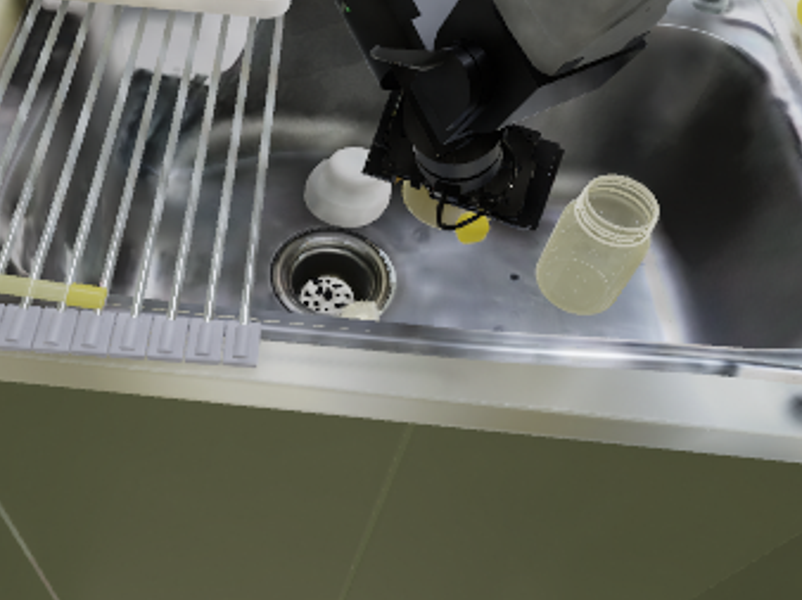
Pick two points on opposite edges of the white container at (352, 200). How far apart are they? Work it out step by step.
Physical size ≈ 7.0 cm
Edge pixels: (326, 159), (367, 223)
Size in pixels = √((367 - 326)² + (223 - 159)²) = 76 px
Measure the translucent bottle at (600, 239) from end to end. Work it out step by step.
Physical size ≈ 12.1 cm
Edge pixels: (566, 310), (630, 180)
Size in pixels = √((630 - 566)² + (310 - 180)²) = 145 px
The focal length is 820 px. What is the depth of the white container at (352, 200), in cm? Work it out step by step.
Distance = focal length · physical size / size in pixels = 820 · 7.0 / 76 = 75.5 cm
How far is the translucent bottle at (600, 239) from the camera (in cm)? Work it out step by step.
Distance = focal length · physical size / size in pixels = 820 · 12.1 / 145 = 68.4 cm
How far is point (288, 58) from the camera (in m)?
0.750
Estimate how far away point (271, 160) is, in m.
0.805
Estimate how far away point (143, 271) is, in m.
0.463
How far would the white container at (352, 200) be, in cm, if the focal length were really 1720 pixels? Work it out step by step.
Distance = focal length · physical size / size in pixels = 1720 · 7.0 / 76 = 158.4 cm
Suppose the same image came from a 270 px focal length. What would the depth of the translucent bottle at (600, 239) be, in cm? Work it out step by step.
Distance = focal length · physical size / size in pixels = 270 · 12.1 / 145 = 22.5 cm
